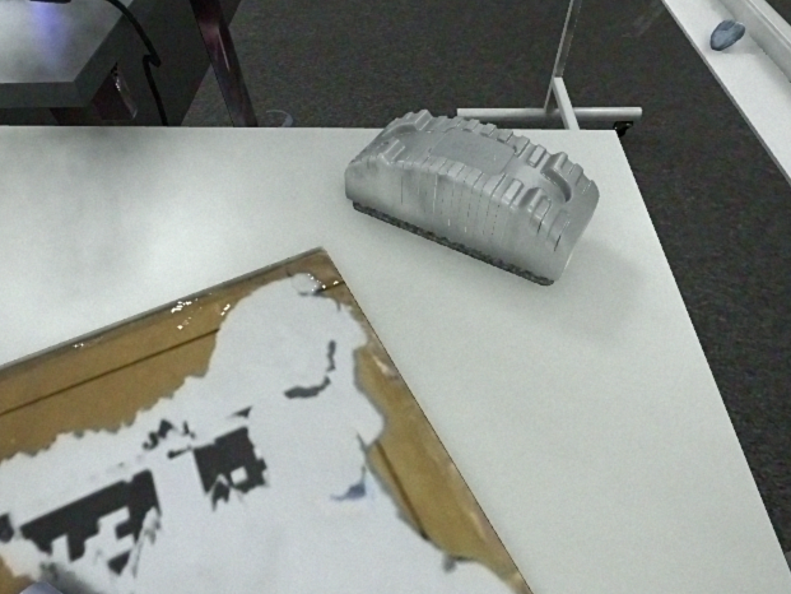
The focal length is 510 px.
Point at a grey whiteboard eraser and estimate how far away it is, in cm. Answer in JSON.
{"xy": [534, 203], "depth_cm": 25.5}
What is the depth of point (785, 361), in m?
1.086
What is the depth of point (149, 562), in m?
0.201
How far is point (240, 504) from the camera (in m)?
0.215
